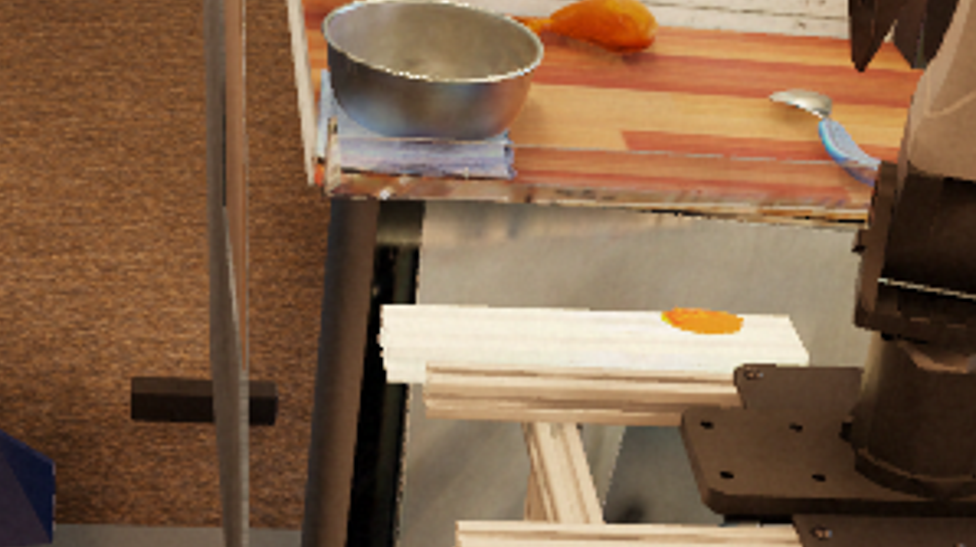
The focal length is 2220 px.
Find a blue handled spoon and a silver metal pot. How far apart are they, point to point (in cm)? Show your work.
Blue handled spoon: at (836, 142), depth ≈ 123.4 cm
Silver metal pot: at (417, 93), depth ≈ 112.4 cm
Gap across the image ≈ 22.4 cm
Depth gap = 123.4 - 112.4 = 11.0 cm
Straight-line distance = √(gap across the image² + depth gap²) = √(22.4² + 11.0²) = 25.0 cm
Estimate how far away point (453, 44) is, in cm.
122.2
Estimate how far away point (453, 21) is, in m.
1.218
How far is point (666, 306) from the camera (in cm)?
121.1
